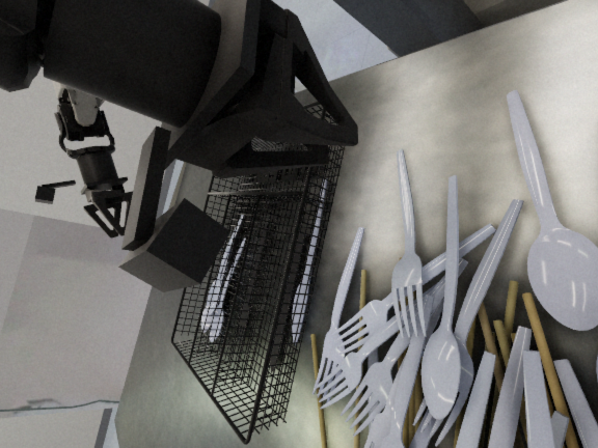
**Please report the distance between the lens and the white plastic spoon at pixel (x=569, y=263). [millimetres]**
Around 175 mm.

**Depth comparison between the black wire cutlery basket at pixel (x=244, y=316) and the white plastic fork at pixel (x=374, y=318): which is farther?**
It's the black wire cutlery basket.

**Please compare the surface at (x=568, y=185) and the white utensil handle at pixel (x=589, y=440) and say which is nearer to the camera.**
The white utensil handle at pixel (x=589, y=440) is closer to the camera.

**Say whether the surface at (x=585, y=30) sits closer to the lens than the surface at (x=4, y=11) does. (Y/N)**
N

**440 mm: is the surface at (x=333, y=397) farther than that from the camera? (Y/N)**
N

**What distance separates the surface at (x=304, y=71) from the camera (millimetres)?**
184 mm from the camera.

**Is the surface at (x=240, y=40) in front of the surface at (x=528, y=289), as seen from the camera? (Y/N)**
Y

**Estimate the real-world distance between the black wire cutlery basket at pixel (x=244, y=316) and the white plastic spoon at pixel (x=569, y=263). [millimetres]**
Approximately 350 mm.

